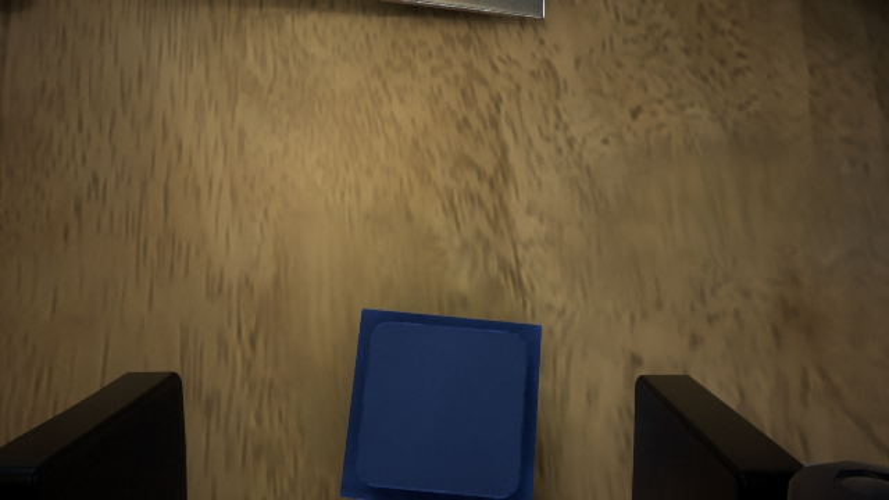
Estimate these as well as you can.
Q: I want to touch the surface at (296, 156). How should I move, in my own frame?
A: Left by 3.1 centimetres / up by 4.4 centimetres / forward by 7.8 centimetres
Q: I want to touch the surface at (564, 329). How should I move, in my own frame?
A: Right by 3.2 centimetres / up by 0.4 centimetres / forward by 6.2 centimetres
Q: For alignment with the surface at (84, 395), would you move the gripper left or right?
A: Left
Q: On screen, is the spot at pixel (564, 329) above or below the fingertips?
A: Above
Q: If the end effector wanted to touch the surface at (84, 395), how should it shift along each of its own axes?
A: Left by 7.6 centimetres / down by 1.0 centimetres / forward by 5.8 centimetres
